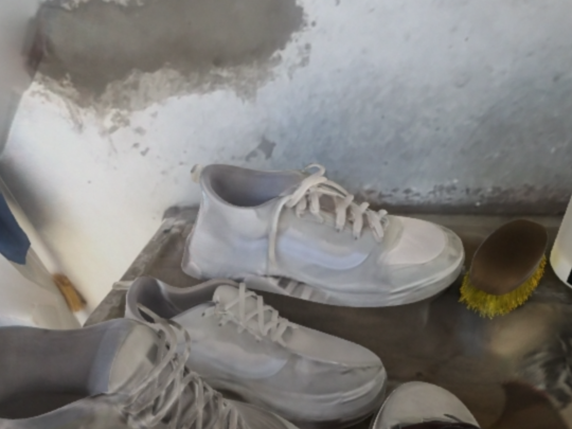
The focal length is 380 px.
Query: Estimate depth: the white grey sneaker at pixel x=286, y=215. Give it in centimeters. Tell me briefly.
Result: 37.9 cm, roughly.
Query: Check: pixel x=83, y=332 nearer than 70 cm to camera? (yes/no)
Result: Yes.
Query: Camera distance of the yellow scrub brush at pixel x=498, y=264? Give it in centimeters. Answer in a sentence.
Result: It's about 37.0 cm away.
Query: How far does the camera sit from pixel x=332, y=287? Give it in centimeters. Answer in a sentence.
Result: That's 39.4 cm.
